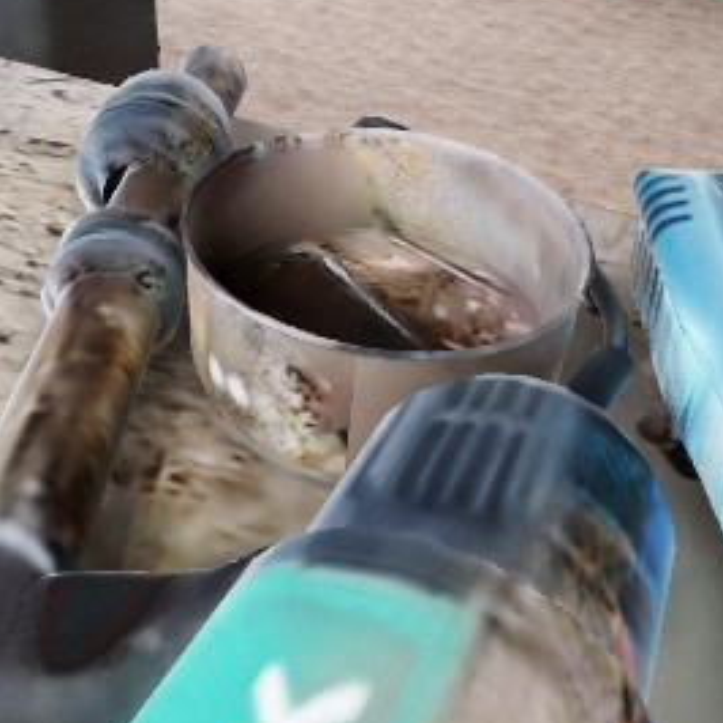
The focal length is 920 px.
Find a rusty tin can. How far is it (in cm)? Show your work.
Location: (379, 259)
Opposite edges: (193, 355), (558, 195)
Size in the image = sqrt((558 - 193)^2 + (355 - 195)^2) = 399 px
Physical size ≈ 11.4 cm
Depth = focal length * physical size / size in the image = 920 * 11.4 / 399 = 26.3 cm
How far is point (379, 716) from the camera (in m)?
0.107
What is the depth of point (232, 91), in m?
0.352
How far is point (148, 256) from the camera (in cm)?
24.7
